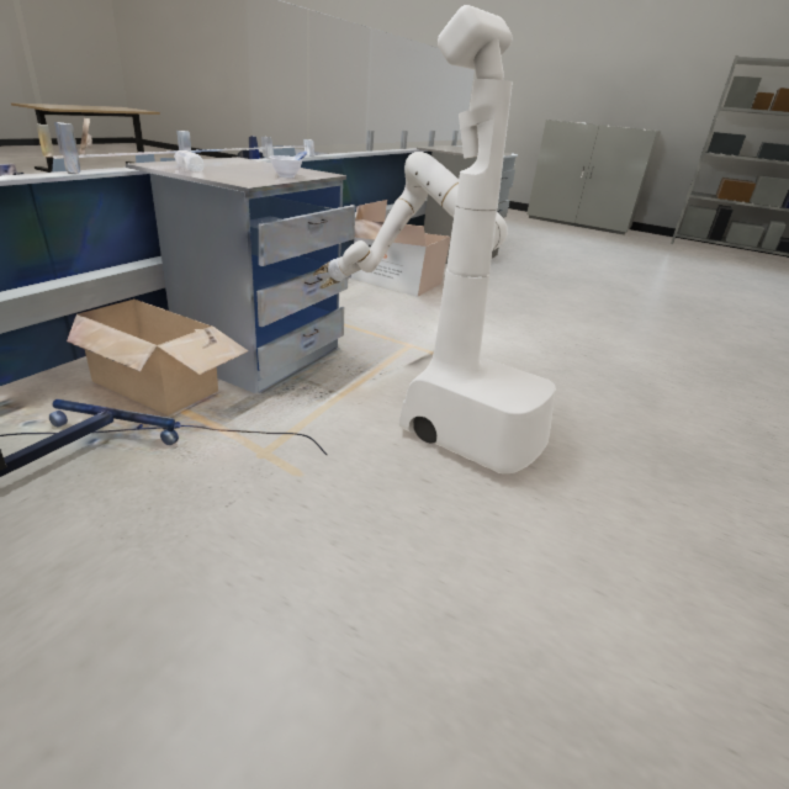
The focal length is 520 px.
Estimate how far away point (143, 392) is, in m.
2.06
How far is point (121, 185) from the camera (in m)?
2.10
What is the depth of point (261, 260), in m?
1.91
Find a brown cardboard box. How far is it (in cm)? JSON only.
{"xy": [168, 356], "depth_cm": 194.8}
